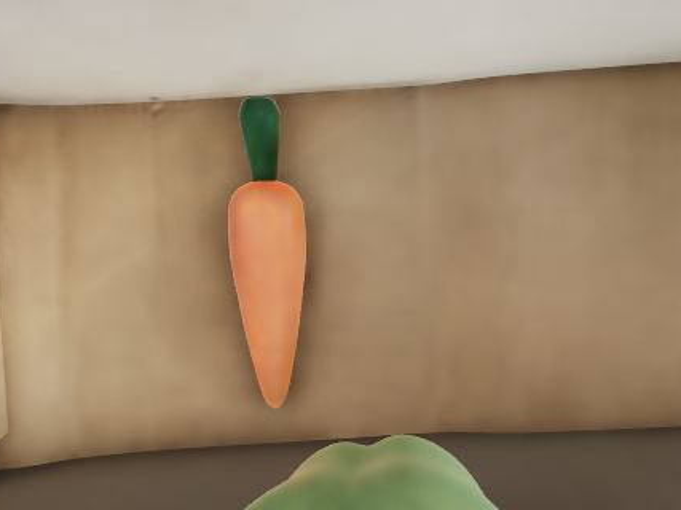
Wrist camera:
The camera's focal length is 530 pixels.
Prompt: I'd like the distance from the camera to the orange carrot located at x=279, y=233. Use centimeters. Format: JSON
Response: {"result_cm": 19.3}

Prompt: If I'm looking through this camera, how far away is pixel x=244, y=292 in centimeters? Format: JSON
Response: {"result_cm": 19.9}

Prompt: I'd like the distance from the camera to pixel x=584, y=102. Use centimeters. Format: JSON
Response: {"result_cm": 20.9}

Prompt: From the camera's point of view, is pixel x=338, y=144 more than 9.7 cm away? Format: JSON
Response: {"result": true}

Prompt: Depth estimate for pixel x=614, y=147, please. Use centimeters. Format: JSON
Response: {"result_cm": 20.8}

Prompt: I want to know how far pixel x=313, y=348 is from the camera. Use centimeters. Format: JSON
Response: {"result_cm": 22.3}

